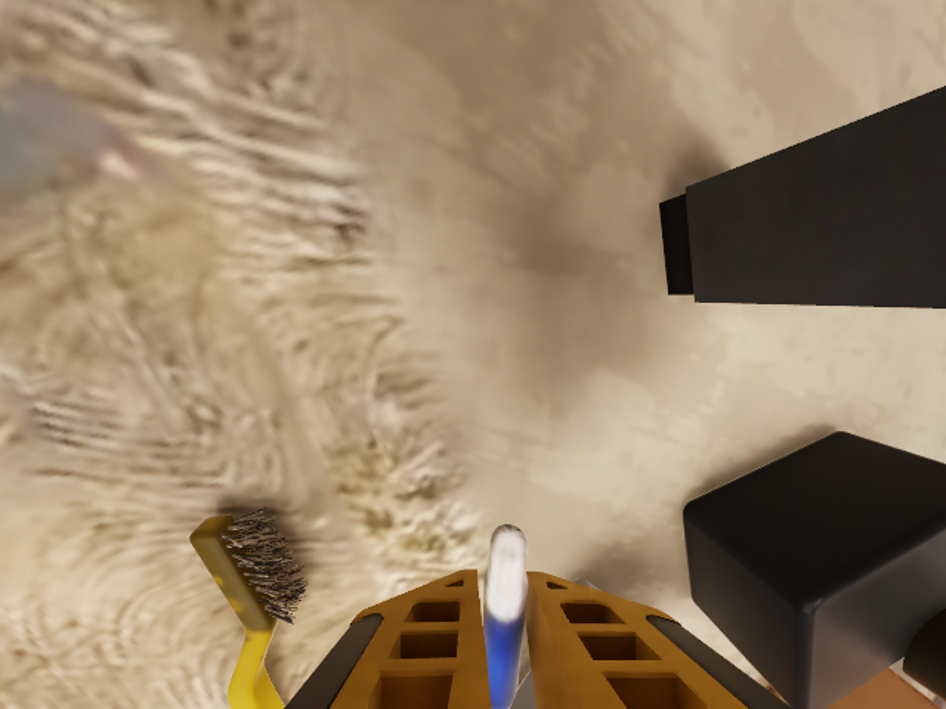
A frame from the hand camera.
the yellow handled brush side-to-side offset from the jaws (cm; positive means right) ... -8.8
